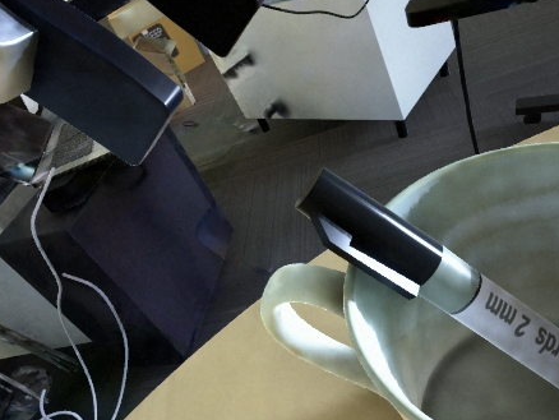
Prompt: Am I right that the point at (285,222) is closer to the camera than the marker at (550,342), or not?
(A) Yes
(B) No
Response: B

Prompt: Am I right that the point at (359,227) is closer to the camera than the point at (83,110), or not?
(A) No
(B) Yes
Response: A

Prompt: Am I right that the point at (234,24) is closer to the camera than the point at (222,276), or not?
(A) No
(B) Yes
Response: B

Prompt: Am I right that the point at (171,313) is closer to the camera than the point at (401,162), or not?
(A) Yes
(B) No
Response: A

